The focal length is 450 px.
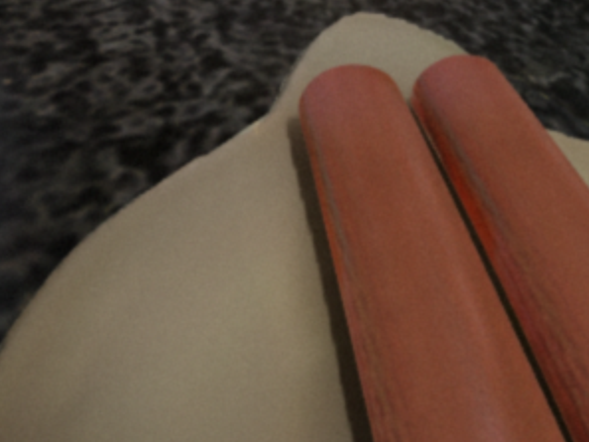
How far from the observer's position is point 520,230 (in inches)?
2.80

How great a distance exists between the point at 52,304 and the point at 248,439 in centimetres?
4.2

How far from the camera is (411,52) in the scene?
132 millimetres

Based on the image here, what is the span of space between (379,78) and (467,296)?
5.4 cm

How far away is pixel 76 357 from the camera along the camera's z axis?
0.085 metres

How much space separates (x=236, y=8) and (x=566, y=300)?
0.463 feet

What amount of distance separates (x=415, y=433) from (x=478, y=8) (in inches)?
6.19

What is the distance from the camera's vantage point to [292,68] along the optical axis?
13.3 cm

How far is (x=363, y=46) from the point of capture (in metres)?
0.135

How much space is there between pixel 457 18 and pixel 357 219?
0.117 m

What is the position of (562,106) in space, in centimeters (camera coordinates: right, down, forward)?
(8.2, -3.5, 11.8)

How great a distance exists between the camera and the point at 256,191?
10.2 centimetres

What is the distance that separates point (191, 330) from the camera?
85 millimetres

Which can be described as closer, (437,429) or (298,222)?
(437,429)

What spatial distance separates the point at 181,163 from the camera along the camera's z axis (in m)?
0.114

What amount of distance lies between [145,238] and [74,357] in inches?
0.91

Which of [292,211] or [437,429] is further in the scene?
[292,211]

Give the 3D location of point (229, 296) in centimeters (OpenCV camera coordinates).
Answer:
(-1.0, 1.3, 8.8)

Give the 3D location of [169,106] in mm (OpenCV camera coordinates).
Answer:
(-30, -31, 127)

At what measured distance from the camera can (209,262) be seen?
93mm
